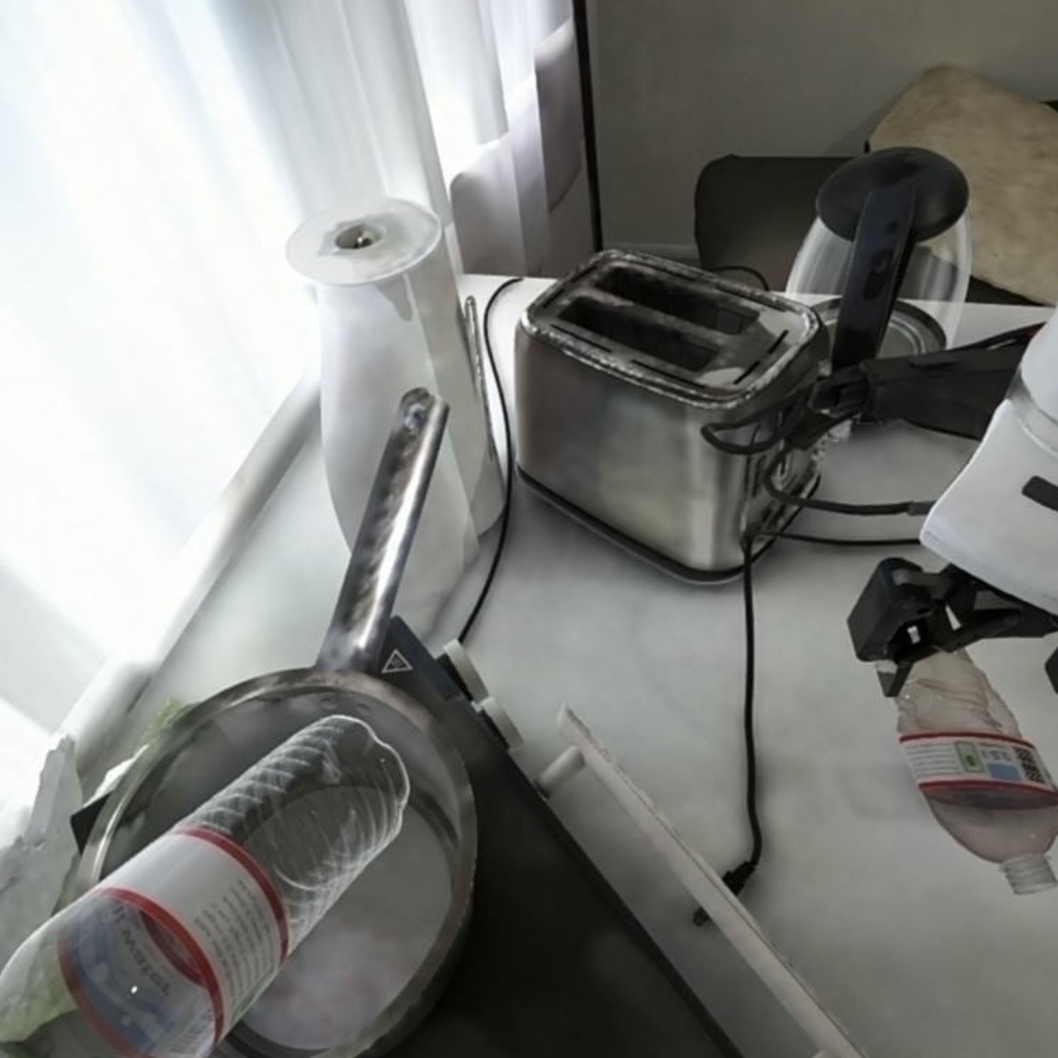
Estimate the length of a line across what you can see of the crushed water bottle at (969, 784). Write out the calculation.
Actual size ≈ 8.0 cm
Opposite edges: (930, 810), (1032, 744)
Size in pixels = √((1032 - 930)² + (810 - 744)²) = 121 px
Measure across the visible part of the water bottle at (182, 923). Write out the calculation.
Actual size ≈ 6.0 cm
Opposite edges: (123, 864), (257, 998)
Size in pixels = √((257 - 123)² + (998 - 864)²) = 190 px
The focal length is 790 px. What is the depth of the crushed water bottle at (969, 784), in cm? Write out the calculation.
Distance from the camera = focal length × actual size / size in pixels = 790 × 8.0 / 121 = 52.2 cm
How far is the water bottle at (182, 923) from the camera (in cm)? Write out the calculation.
Distance from the camera = focal length × actual size / size in pixels = 790 × 6.0 / 190 = 24.9 cm
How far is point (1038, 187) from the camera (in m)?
1.365
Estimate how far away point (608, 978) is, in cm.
32.0
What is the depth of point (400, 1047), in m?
0.317
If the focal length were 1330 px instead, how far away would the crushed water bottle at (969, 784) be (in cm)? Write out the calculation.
Distance from the camera = focal length × actual size / size in pixels = 1330 × 8.0 / 121 = 87.9 cm
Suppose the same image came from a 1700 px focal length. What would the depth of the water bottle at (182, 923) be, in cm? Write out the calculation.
Distance from the camera = focal length × actual size / size in pixels = 1700 × 6.0 / 190 = 53.7 cm
